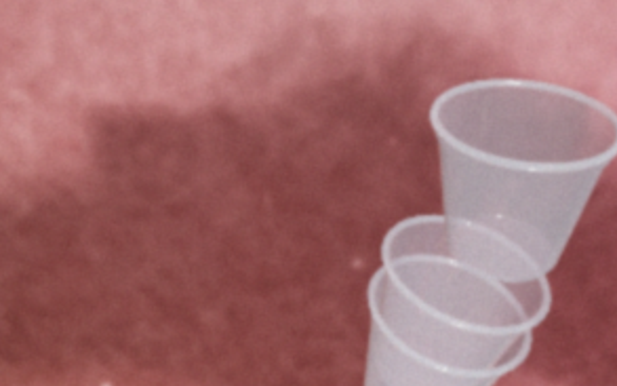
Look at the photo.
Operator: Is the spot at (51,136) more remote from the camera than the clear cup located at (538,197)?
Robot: Yes
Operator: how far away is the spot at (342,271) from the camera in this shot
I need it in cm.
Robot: Roughly 18.9 centimeters
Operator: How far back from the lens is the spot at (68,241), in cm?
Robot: Roughly 19.1 centimeters
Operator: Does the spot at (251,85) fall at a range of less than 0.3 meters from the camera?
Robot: Yes
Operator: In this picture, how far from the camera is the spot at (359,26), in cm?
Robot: Roughly 16.4 centimeters
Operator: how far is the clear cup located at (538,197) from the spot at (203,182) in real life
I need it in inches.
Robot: Roughly 3.4 inches
